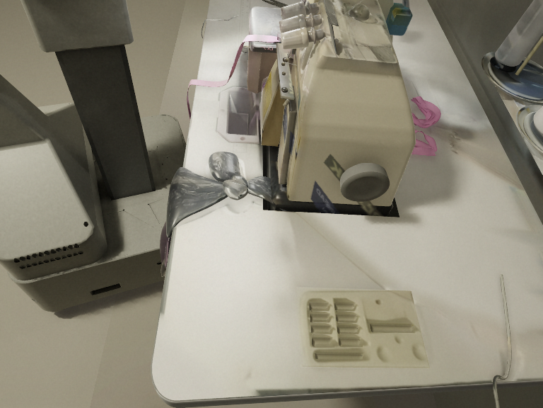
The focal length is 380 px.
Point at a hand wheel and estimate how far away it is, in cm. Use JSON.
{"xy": [361, 177], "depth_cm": 46.7}
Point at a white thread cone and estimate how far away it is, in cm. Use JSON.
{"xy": [524, 34], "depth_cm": 58.6}
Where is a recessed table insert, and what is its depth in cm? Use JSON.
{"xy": [234, 100], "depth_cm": 68.8}
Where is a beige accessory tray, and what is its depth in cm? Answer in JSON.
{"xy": [399, 342], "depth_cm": 45.3}
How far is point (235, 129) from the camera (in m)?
0.72
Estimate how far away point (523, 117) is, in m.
0.57
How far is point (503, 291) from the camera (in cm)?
50.7
